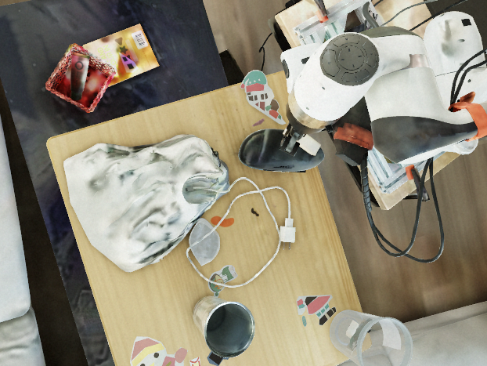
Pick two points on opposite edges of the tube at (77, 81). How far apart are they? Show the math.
Physical size ≈ 13.0 cm
Edge pixels: (75, 100), (81, 54)
Size in the image = √((81 − 75)² + (100 − 54)²) = 46 px
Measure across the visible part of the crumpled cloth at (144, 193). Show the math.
Physical size ≈ 27.3 cm
Edge pixels: (81, 225), (219, 157)
Size in the image = √((219 − 81)² + (225 − 157)²) = 154 px
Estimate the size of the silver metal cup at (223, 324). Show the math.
Physical size ≈ 9.0 cm
Edge pixels: (203, 336), (249, 310)
Size in the image = √((249 − 203)² + (336 − 310)²) = 53 px
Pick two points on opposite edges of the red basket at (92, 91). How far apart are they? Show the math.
Physical size ≈ 13.8 cm
Edge pixels: (57, 64), (104, 92)
Size in the image = √((104 − 57)² + (92 − 64)²) = 55 px
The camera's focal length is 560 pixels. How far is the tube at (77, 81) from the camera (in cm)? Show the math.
Depth = focal length × physical size ÷ size in the image = 560 × 13.0 ÷ 46 = 158.3 cm
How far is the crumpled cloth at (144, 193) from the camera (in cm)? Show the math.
Depth = focal length × physical size ÷ size in the image = 560 × 27.3 ÷ 154 = 99.3 cm
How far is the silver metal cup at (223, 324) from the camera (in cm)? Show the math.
Depth = focal length × physical size ÷ size in the image = 560 × 9.0 ÷ 53 = 95.1 cm
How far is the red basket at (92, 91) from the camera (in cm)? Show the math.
Depth = focal length × physical size ÷ size in the image = 560 × 13.8 ÷ 55 = 140.5 cm
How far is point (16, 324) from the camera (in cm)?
140.9
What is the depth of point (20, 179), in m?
1.844
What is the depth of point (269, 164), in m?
1.072
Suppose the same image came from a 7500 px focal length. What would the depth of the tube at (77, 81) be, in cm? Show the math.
Depth = focal length × physical size ÷ size in the image = 7500 × 13.0 ÷ 46 = 2119.6 cm
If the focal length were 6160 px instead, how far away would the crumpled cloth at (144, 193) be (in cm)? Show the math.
Depth = focal length × physical size ÷ size in the image = 6160 × 27.3 ÷ 154 = 1092.0 cm
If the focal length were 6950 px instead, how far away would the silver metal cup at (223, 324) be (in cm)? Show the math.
Depth = focal length × physical size ÷ size in the image = 6950 × 9.0 ÷ 53 = 1180.2 cm
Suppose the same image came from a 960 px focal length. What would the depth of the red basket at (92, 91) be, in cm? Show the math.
Depth = focal length × physical size ÷ size in the image = 960 × 13.8 ÷ 55 = 240.9 cm
